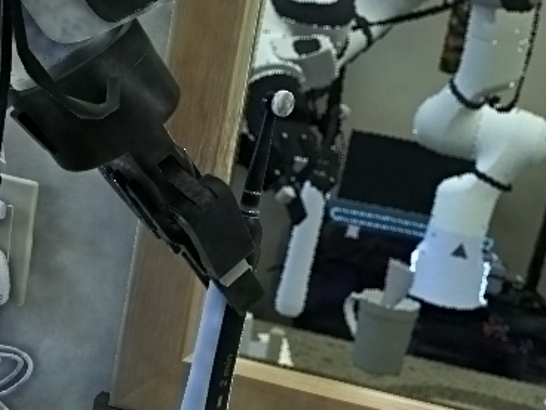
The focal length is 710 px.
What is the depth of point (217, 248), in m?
0.363
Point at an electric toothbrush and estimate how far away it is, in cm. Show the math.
Pixel: (214, 366)
Edge pixels: (191, 366), (232, 374)
Size in pixels = √((232 − 191)² + (374 − 366)²) = 42 px
Physical size ≈ 2.6 cm
Depth = focal length × physical size / size in pixels = 710 × 2.6 / 42 = 44.0 cm
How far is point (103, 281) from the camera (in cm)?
63.8
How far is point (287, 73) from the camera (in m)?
0.583
